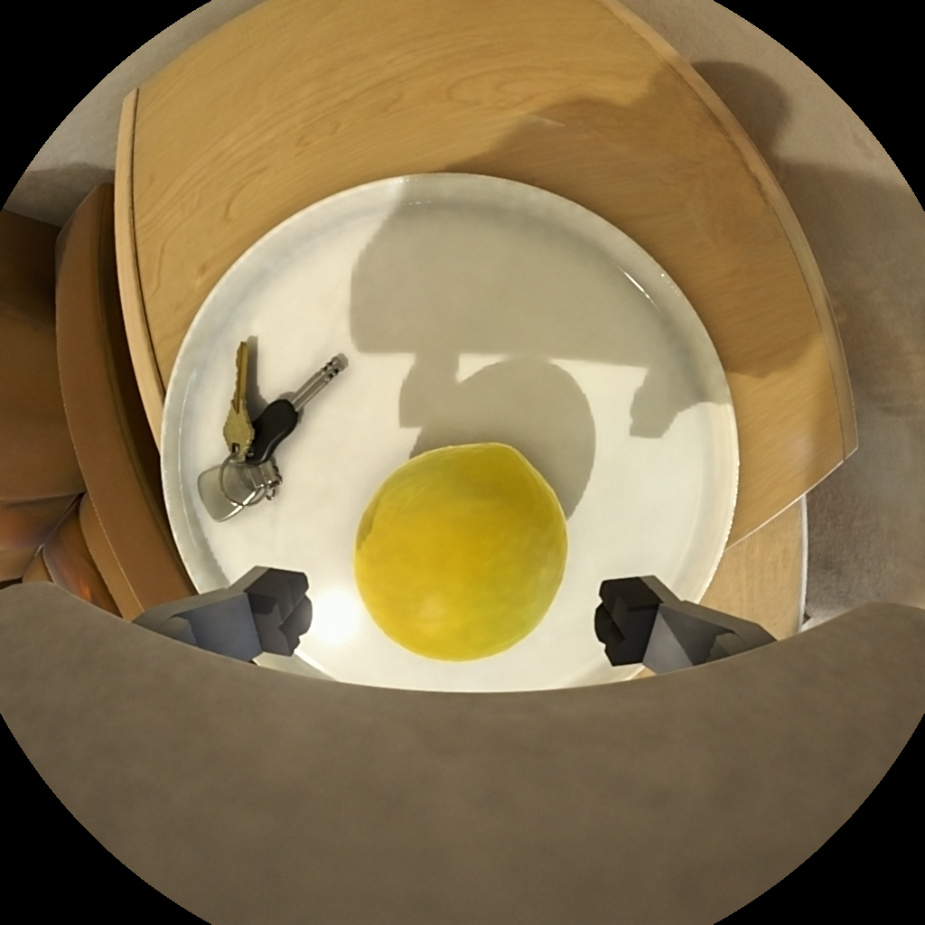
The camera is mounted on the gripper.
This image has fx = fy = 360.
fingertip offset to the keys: 10.1 centimeters left, 1.5 centimeters up, 5.7 centimeters forward
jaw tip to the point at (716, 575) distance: 21.1 centimeters
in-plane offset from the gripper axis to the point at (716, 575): 17.6 centimeters right, 5.8 centimeters down
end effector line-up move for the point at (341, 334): 4.7 centimeters left, 8.0 centimeters up
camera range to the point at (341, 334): 13.5 centimeters
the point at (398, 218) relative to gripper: 2.4 centimeters left, 13.0 centimeters up, 5.7 centimeters forward
